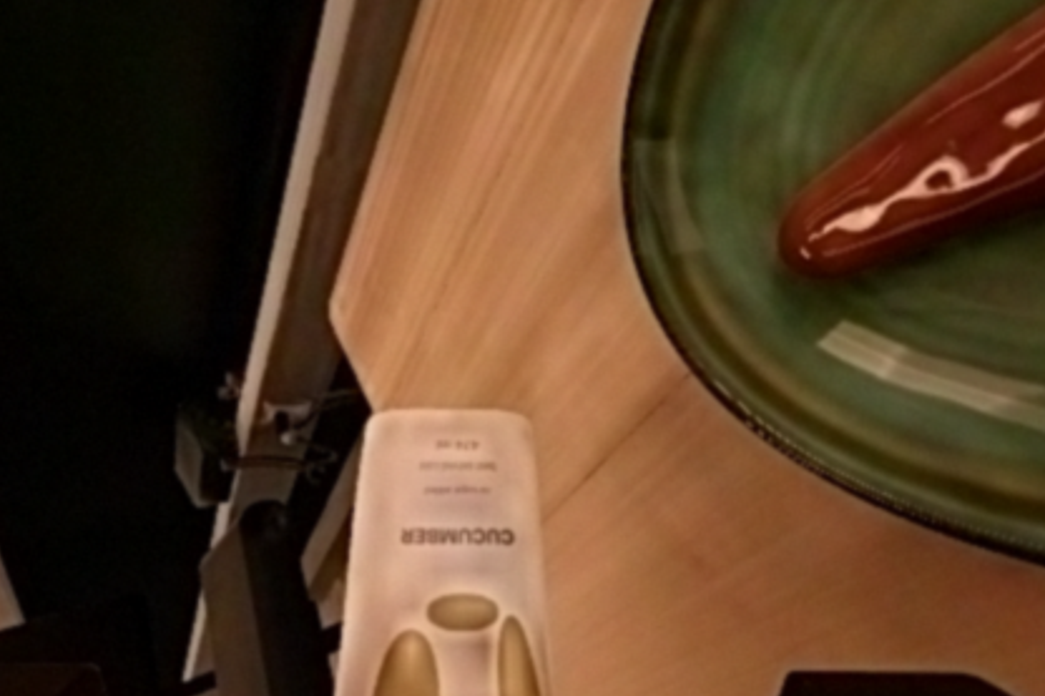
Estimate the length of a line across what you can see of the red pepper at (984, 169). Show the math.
Actual span ≈ 3.5 cm
Endpoints: (930, 88), (1017, 218)
Apparent span = √((1017 - 930)² + (218 - 88)²) = 156 px
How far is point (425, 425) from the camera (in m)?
0.159
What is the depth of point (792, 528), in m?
0.172
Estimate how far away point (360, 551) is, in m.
0.136
